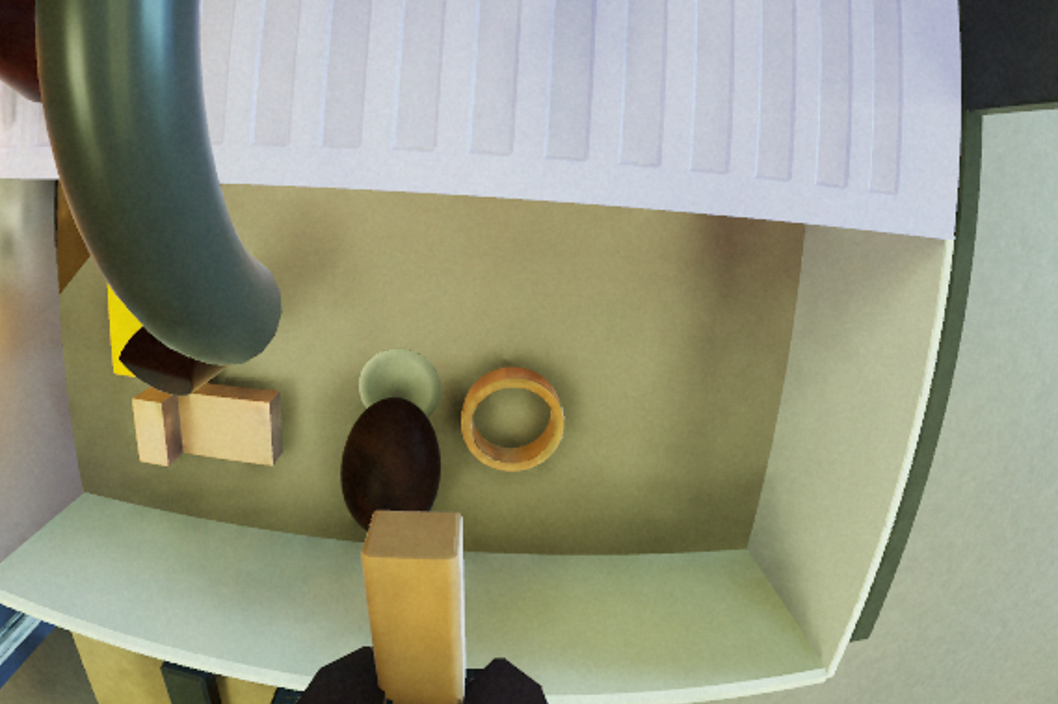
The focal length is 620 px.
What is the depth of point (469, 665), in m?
0.184
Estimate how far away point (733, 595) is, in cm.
22.4
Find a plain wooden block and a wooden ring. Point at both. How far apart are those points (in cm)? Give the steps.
Plain wooden block: at (214, 433), depth ≈ 23.6 cm
Wooden ring: at (515, 379), depth ≈ 23.2 cm
Difference in the image plane ≈ 12.8 cm
Depth difference = 23.6 − 23.2 = 0.4 cm
Straight-line distance = √(difference in the image plane² + depth difference²) = √(12.8² + 0.4²) = 12.8 cm
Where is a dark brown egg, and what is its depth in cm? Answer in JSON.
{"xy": [382, 446], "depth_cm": 21.5}
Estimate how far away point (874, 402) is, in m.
0.178
